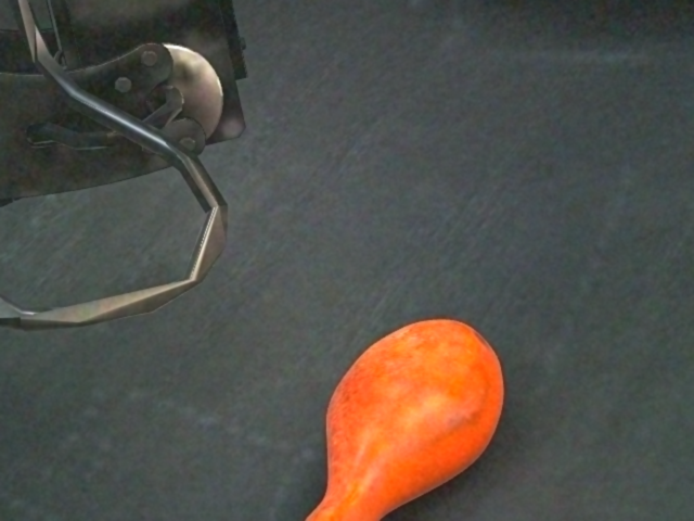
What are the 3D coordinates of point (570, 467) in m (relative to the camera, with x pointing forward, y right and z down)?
(0.574, 0.055, 0.051)

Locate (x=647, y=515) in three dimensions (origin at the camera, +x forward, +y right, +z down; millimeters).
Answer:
(549, 71, 60)

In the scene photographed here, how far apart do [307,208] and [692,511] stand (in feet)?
0.704

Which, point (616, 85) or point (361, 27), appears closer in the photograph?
point (616, 85)

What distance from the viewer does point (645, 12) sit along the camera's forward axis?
28.95 inches

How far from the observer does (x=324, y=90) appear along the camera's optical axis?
77.9 cm

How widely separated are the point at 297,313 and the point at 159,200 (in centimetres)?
10.4

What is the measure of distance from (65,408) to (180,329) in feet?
0.136

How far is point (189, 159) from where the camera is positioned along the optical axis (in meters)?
0.480

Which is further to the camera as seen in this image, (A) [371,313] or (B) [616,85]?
(B) [616,85]

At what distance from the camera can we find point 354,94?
768mm

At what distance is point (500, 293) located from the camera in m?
0.645

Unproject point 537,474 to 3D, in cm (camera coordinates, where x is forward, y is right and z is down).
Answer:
(57.7, 4.7, 5.3)

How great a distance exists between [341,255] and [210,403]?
0.215ft

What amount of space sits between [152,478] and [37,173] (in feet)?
0.451

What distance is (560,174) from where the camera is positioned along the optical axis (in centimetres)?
68.1

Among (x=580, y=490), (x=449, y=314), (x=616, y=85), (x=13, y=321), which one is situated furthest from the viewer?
(x=616, y=85)

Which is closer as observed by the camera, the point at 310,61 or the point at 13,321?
the point at 13,321

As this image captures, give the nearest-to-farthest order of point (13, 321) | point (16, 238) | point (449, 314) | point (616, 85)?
point (13, 321) → point (449, 314) → point (616, 85) → point (16, 238)

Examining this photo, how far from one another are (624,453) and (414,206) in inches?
5.93

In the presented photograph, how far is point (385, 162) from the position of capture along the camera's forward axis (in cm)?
72.6

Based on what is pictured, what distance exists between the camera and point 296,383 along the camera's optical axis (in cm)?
64.9

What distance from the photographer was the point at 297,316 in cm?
67.6
